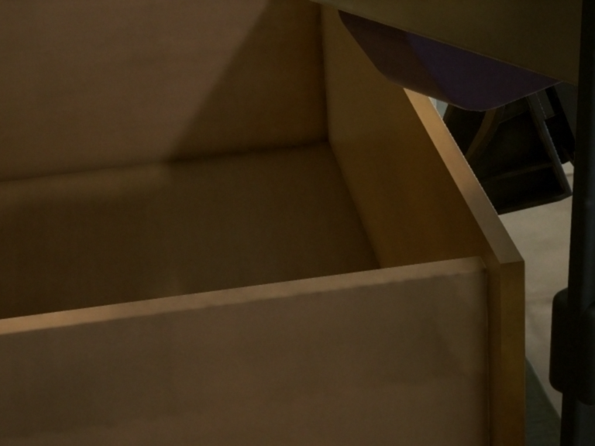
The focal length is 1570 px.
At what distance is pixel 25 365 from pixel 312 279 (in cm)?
12.8

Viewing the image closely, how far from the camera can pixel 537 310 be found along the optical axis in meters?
1.736

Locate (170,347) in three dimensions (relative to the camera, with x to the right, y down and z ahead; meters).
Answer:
(-0.055, 0.053, 0.671)

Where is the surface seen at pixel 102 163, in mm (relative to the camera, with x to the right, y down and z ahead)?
(-143, -43, 1147)

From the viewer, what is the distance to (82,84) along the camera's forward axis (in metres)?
1.117

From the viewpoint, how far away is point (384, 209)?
943mm

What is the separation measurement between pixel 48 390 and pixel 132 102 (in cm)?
48.4

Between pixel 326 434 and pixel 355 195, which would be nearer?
pixel 326 434

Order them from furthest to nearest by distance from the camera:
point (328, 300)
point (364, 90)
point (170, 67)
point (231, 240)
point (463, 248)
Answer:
point (170, 67)
point (231, 240)
point (364, 90)
point (463, 248)
point (328, 300)

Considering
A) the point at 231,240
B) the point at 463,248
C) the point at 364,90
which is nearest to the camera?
the point at 463,248

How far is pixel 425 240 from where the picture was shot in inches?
32.19

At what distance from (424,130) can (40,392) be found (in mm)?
238

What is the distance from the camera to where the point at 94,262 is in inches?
40.22

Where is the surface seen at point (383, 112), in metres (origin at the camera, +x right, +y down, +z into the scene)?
(0.050, -0.063, 0.899)

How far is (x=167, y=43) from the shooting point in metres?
1.113

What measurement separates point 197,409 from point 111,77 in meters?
0.477

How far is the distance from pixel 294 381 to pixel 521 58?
0.340m

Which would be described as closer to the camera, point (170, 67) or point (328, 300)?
point (328, 300)

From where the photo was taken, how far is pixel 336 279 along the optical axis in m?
0.677

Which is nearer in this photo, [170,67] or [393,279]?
[393,279]

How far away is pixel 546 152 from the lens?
35.09 inches

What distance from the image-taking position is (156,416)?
0.686 meters

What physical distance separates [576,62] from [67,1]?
77.4cm
